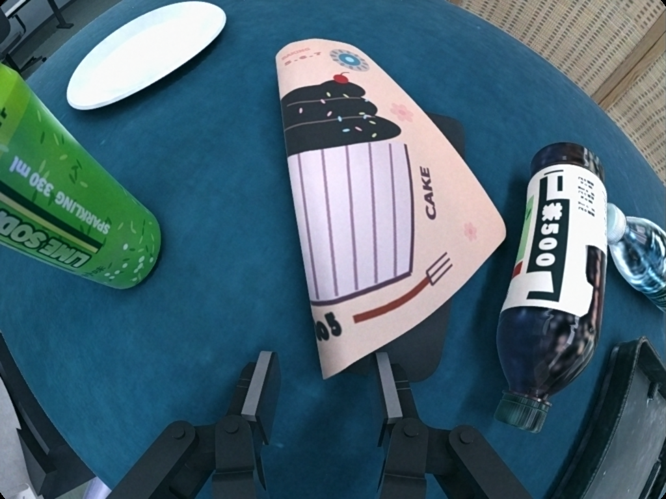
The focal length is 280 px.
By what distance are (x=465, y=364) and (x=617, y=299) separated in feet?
0.658

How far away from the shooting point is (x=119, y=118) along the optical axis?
191 mm

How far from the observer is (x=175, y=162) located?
18.0cm

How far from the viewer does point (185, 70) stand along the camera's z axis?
0.695ft

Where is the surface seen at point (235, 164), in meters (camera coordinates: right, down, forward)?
(-0.067, -0.059, 0.182)

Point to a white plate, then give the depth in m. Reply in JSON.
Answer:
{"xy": [139, 68], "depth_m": 0.212}

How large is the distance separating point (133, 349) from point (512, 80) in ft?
1.449

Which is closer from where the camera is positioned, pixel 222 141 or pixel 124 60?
pixel 222 141

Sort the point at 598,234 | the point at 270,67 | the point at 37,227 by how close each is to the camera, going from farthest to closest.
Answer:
the point at 270,67 → the point at 598,234 → the point at 37,227

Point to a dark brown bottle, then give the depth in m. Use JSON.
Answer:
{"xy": [555, 340], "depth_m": 0.103}

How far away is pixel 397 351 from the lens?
0.498 ft

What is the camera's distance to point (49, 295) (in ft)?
0.461

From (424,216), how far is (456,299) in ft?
0.208

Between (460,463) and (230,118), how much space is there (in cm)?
24.3

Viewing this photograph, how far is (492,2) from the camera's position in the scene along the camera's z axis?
1.458ft

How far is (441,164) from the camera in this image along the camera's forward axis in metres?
0.172

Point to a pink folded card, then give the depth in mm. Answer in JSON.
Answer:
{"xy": [403, 265], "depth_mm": 119}

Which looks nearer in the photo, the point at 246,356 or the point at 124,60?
the point at 246,356

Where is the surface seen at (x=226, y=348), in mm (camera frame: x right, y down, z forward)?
(-60, 56, 147)

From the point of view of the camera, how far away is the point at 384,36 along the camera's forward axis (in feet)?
0.807
